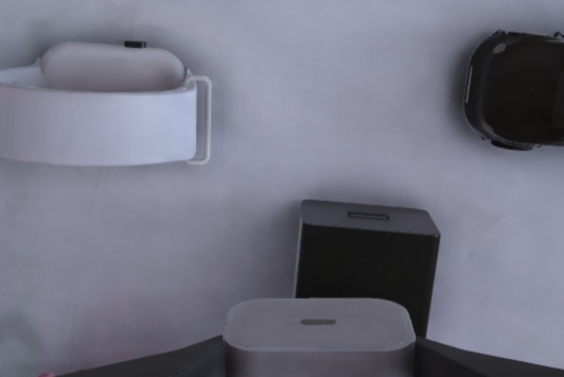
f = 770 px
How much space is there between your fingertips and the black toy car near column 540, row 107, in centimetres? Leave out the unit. 9.7
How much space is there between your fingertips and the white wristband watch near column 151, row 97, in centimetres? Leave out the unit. 8.0
